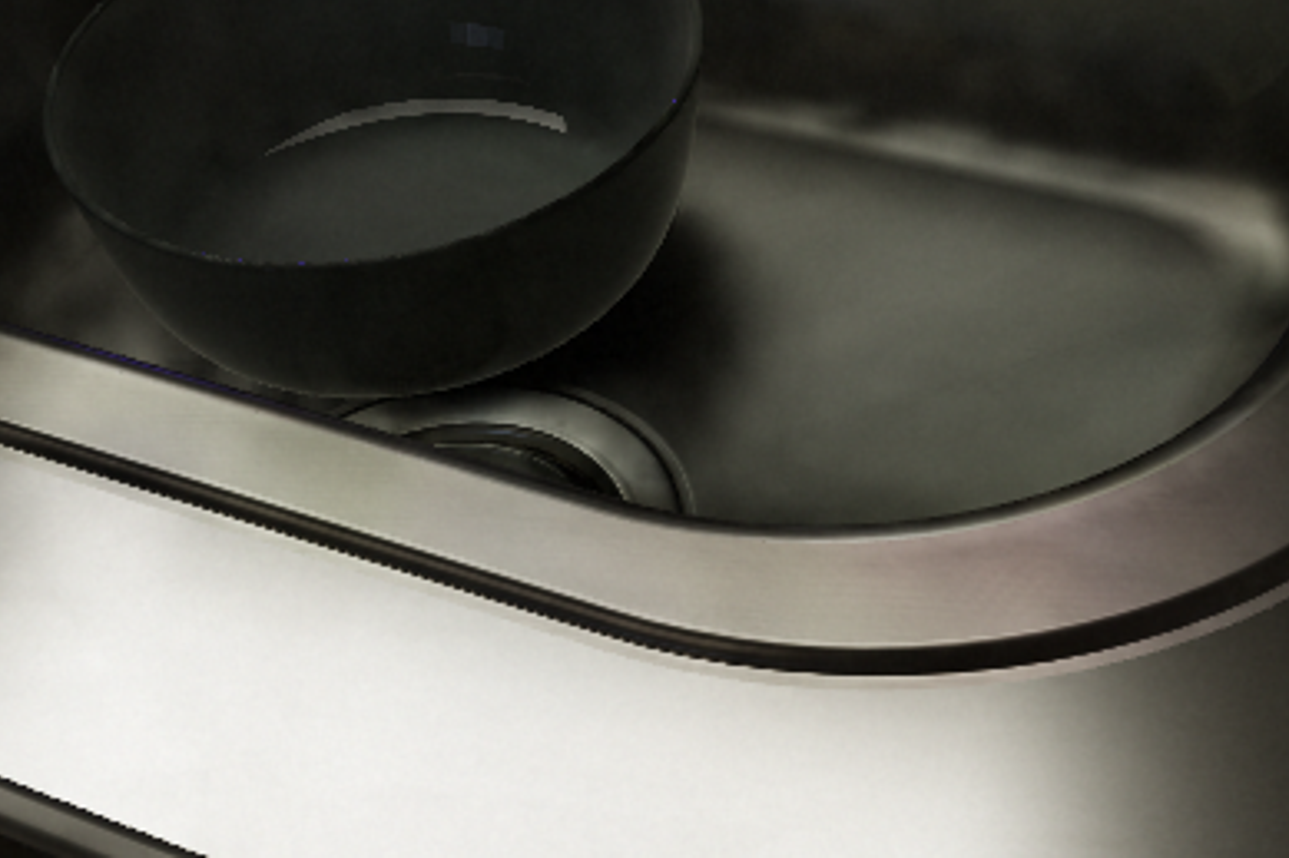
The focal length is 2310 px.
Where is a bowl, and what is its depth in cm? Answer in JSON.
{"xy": [306, 117], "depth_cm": 69.8}
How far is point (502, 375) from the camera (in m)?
0.62
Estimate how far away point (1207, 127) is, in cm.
65.3
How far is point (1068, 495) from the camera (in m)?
0.35
